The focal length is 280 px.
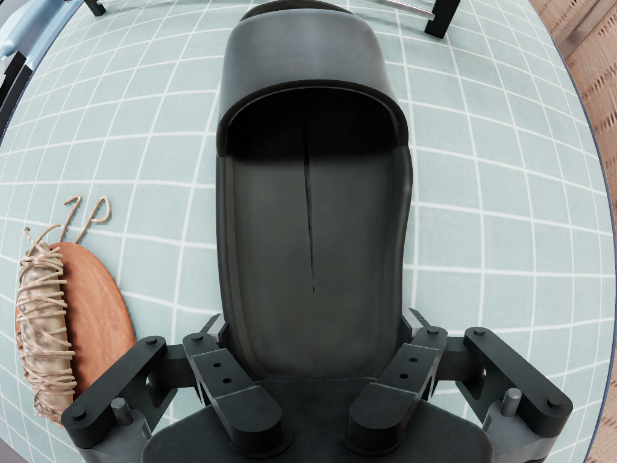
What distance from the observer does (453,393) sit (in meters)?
0.141

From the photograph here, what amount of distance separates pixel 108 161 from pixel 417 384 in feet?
0.776

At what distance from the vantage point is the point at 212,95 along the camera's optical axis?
18.6cm

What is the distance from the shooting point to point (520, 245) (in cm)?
15.8

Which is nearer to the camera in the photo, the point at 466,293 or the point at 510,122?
the point at 466,293

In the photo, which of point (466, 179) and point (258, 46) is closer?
point (258, 46)

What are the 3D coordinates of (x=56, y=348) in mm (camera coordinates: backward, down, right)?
(-125, 78, -168)

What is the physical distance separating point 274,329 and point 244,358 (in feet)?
0.066

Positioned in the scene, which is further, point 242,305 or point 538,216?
point 538,216

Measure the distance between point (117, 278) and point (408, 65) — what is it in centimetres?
26.5

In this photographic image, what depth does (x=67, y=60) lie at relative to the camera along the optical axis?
21.4 cm

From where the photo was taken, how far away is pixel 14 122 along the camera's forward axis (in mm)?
202

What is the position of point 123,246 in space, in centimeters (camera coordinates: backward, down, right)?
(-16.5, 1.0, -12.6)

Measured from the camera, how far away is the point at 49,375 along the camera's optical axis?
0.378 feet

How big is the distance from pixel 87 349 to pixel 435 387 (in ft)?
0.686

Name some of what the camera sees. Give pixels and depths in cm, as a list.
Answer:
- shoe rack (446, 11): 16.5 cm

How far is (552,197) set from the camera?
164 millimetres

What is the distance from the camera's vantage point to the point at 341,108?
0.156 metres
